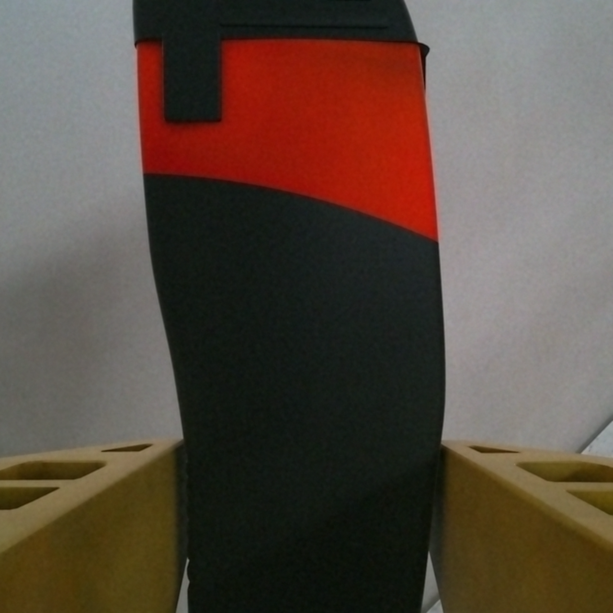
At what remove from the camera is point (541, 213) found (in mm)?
299

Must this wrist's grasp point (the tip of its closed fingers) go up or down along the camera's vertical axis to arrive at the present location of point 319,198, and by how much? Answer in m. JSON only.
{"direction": "up", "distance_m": 0.041}

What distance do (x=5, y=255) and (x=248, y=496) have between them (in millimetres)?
122

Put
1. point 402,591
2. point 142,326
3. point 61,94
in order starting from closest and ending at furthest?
point 402,591, point 61,94, point 142,326

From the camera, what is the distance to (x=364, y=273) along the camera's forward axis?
70mm

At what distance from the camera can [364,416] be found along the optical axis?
0.071 m

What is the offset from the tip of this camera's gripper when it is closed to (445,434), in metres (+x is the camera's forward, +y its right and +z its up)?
(0.224, 0.080, -0.048)

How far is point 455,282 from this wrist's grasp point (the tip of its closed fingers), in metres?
0.205

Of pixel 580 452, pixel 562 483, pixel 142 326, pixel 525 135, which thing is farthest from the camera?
pixel 580 452

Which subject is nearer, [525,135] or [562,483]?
[562,483]

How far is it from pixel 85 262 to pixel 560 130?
250 mm

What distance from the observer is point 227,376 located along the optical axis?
7.1 cm

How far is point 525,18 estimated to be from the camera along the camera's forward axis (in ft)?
0.805

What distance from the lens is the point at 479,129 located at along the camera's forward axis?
0.821ft

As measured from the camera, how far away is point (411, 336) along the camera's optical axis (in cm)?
7.1

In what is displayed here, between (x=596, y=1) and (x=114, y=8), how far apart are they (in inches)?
9.63

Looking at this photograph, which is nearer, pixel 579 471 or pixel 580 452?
pixel 579 471

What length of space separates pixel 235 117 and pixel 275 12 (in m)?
0.014

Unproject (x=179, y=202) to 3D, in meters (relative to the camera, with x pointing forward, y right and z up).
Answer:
(0.070, -0.017, 0.014)

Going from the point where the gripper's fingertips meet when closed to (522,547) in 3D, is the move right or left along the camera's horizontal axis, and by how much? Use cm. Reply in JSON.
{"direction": "right", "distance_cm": 1.9}

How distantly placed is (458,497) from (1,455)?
0.518ft

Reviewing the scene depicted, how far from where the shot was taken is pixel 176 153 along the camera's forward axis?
0.069 metres

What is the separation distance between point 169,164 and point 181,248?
0.011 metres

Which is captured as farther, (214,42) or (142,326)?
(142,326)

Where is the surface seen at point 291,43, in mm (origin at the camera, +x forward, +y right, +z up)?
(68, -2, 34)

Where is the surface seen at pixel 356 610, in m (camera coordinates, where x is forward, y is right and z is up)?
(0.073, 0.007, -0.041)

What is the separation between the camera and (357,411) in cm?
7.1
